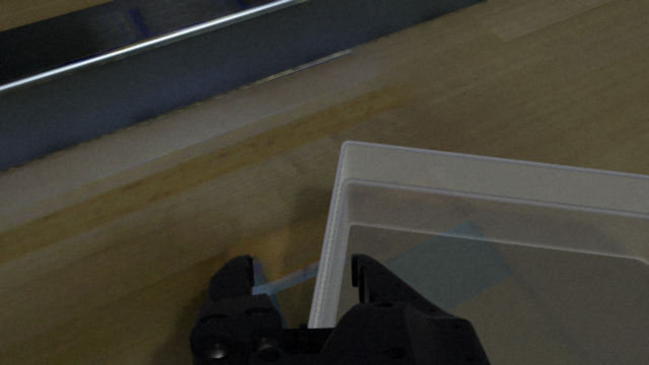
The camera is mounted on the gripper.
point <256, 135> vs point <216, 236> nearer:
Point <216, 236>.
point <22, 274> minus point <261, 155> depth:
-48 mm.
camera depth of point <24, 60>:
279 mm.
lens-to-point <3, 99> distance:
270 mm.
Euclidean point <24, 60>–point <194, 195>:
108 mm.
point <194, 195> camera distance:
289 mm.
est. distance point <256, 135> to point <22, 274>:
136 mm.
